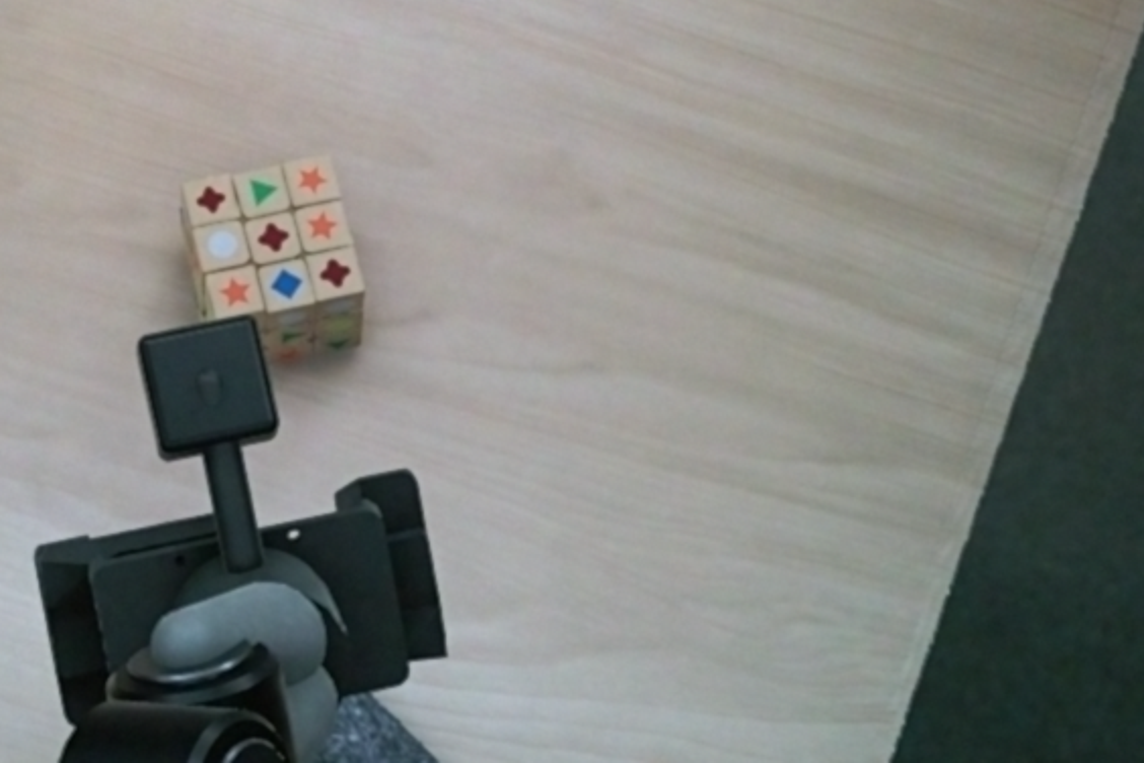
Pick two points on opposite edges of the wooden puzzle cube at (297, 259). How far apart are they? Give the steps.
True size ~ 6.4 cm
Edge pixels: (192, 280), (354, 249)
Size in pixels = sqrt((354 - 192)**2 + (280 - 249)**2) = 165 px
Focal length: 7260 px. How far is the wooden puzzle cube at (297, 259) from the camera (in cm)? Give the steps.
Depth = focal length * true size / size in pixels = 7260 * 6.4 / 165 = 281.6 cm
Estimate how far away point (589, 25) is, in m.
2.767
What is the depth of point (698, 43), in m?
2.763
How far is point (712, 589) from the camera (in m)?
2.677
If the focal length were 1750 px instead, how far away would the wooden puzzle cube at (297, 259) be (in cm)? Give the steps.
Depth = focal length * true size / size in pixels = 1750 * 6.4 / 165 = 67.9 cm
